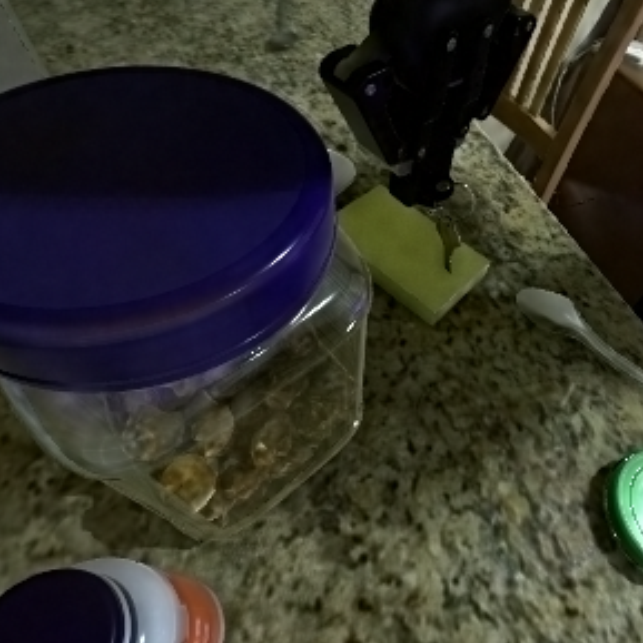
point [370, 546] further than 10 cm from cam yes
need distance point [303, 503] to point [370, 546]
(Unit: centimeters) 4.2
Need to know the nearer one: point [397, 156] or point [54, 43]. point [397, 156]
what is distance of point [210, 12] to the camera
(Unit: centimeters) 58.4
